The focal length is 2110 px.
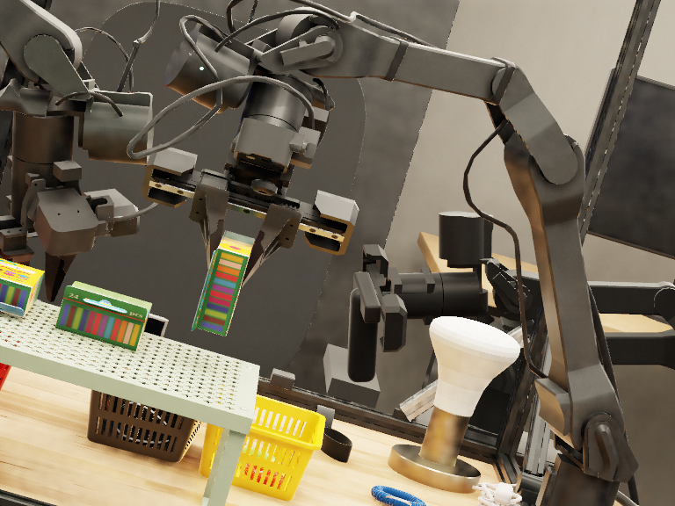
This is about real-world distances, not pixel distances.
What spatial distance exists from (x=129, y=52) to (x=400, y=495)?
1332 millimetres

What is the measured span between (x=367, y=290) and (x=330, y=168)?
707mm

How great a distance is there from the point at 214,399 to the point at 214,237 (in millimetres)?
177

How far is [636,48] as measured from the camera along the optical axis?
2.34 meters

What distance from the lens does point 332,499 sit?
2038 mm

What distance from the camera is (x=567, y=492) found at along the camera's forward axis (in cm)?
204.1

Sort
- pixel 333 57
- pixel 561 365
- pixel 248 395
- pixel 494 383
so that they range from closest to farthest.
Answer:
1. pixel 248 395
2. pixel 333 57
3. pixel 561 365
4. pixel 494 383

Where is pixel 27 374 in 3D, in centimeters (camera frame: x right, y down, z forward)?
(-31.8, 12.5, 217.1)

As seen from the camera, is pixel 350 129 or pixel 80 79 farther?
pixel 350 129

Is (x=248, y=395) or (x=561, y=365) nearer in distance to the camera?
(x=248, y=395)

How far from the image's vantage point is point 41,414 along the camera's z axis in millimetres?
2026

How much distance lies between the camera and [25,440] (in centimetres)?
191.4

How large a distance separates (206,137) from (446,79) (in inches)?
54.42

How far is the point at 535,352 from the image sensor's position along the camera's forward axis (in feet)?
7.81

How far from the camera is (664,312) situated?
2593 mm

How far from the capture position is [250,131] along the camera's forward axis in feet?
5.86

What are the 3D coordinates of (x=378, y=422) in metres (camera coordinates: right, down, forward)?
(0.047, 0.193, 2.412)
